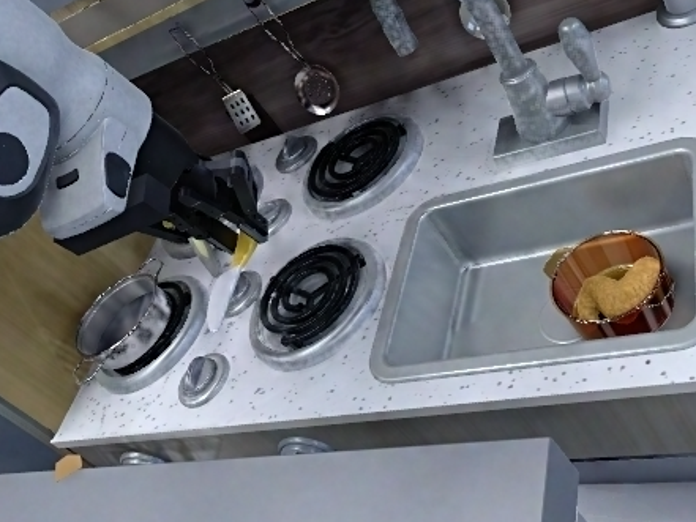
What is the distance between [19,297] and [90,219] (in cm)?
26.0

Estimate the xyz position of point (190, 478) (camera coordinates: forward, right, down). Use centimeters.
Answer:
(54.6, -10.3, 14.2)

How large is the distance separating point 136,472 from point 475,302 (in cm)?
30.5

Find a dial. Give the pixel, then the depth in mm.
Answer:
[198, 376], 715 mm

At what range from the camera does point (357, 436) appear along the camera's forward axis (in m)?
0.64

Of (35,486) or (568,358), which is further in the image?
(35,486)

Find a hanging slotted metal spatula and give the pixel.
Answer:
[235,95]

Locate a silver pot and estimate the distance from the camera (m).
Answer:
(136, 311), 0.821 m

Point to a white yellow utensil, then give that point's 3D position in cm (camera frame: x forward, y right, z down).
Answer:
(218,297), at (71.3, -11.1, 3.1)

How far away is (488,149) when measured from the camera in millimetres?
716

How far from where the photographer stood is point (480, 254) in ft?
2.37

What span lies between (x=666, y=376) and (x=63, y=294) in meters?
0.59

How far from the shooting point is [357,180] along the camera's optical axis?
30.26 inches

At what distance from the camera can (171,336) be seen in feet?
2.55

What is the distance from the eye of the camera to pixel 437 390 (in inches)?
22.54

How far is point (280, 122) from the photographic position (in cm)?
93.4

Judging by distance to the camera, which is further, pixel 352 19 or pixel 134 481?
pixel 352 19

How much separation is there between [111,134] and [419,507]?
0.34 meters

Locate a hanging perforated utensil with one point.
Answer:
[319,101]

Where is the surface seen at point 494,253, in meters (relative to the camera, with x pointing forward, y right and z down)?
(0.717, 0.129, -0.007)

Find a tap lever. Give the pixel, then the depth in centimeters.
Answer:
[578, 38], 59.0 centimeters

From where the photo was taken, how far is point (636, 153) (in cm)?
60.7

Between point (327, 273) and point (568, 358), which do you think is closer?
point (568, 358)
